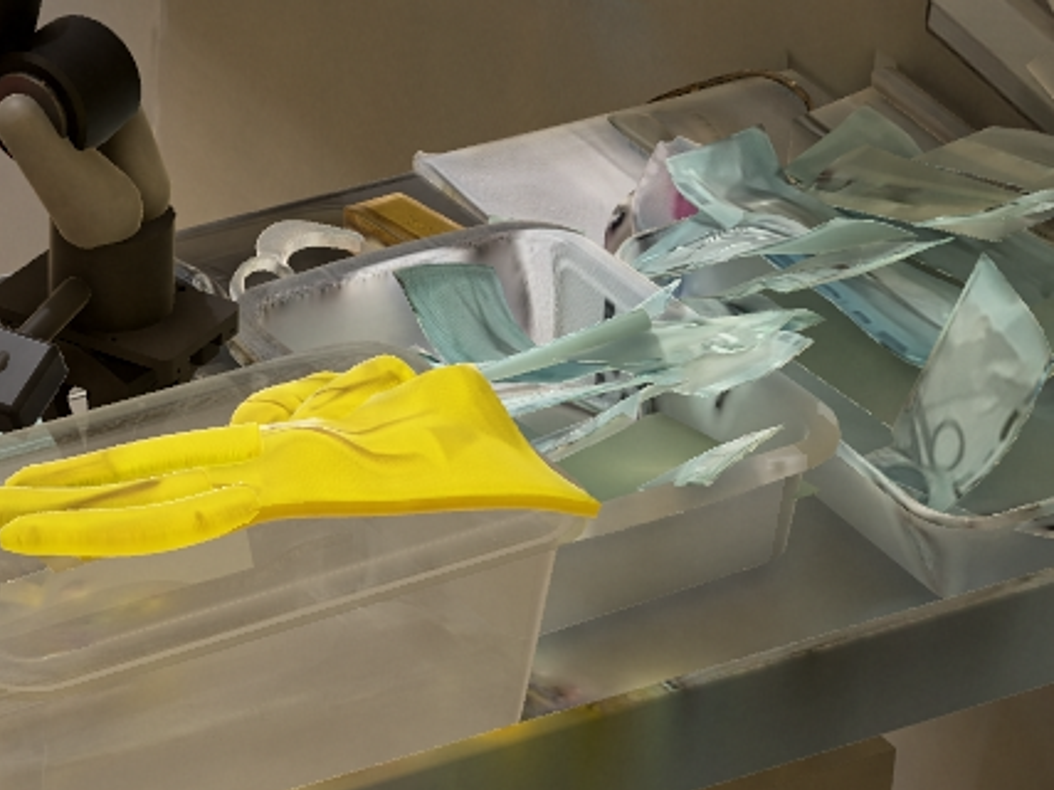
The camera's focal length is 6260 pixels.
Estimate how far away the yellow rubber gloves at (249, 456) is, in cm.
281.2
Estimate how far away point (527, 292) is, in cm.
300.9
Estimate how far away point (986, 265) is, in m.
2.865
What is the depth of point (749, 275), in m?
3.047
